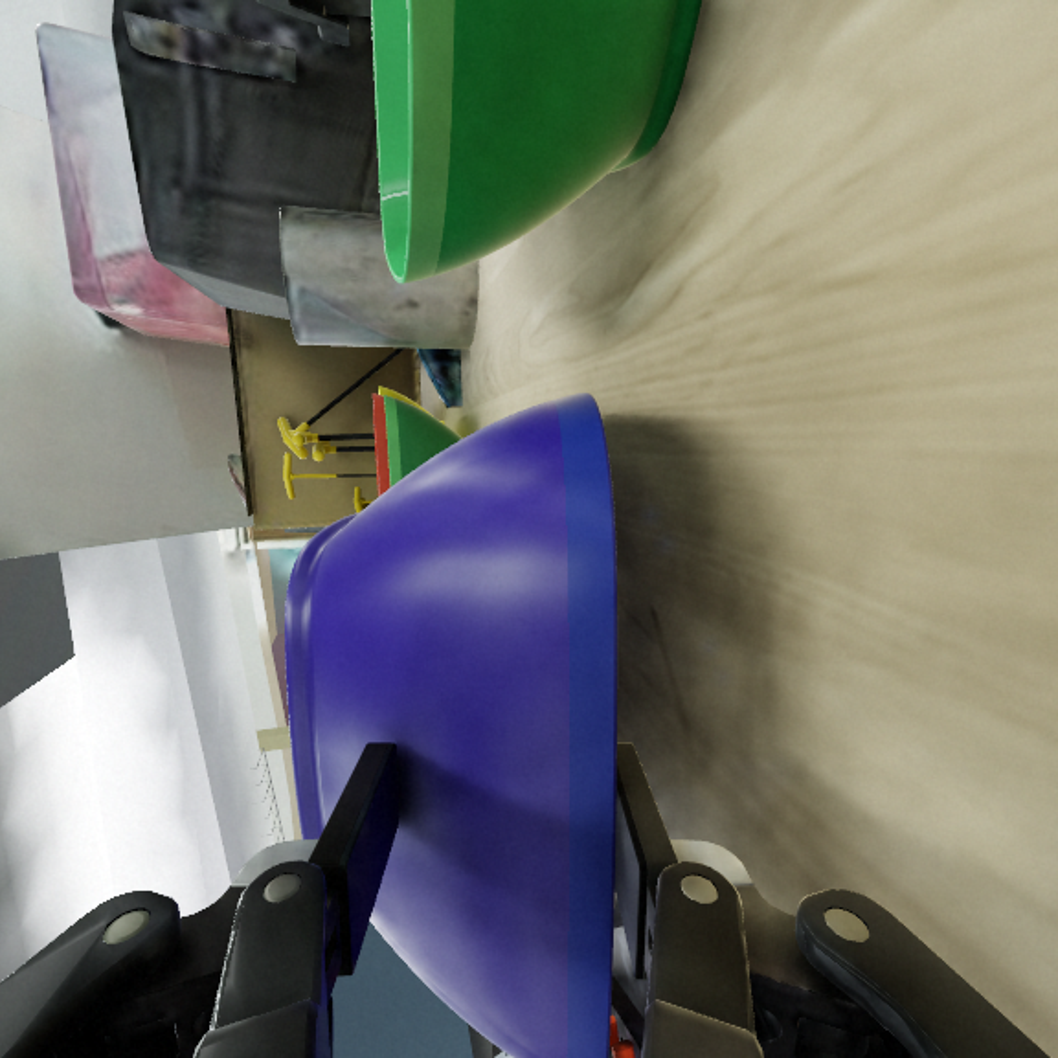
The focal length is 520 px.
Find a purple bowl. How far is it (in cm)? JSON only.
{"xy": [502, 612], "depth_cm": 10.5}
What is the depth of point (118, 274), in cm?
88.7
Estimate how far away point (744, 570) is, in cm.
14.0
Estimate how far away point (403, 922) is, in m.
0.13
